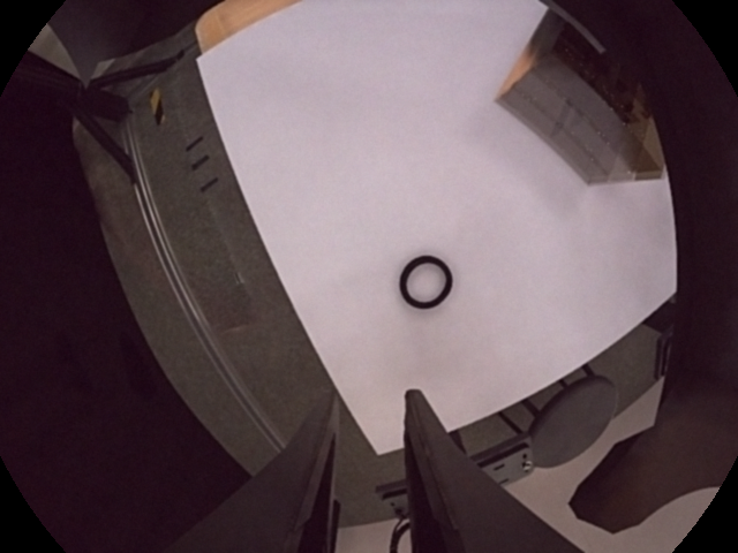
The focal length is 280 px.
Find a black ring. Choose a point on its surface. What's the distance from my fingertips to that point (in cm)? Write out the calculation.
Where the fingertips would meet: pixel (371, 400), depth ≈ 9.6 cm
Black ring: pixel (449, 283), depth ≈ 23.7 cm
Forward = object depth − fingertip depth = 23.7 − 9.6 = 14.1 cm
Right of the fingertips ≈ 6.8 cm
Down from the fingertips ≈ -3.9 cm
Straight-line distance = √(forward² + right² + down²) = √(14.1² + 6.8² + (-3.9)²) = 16.1 cm
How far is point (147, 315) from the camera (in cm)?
95.3
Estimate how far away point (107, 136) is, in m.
0.635
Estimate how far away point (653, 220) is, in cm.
22.3
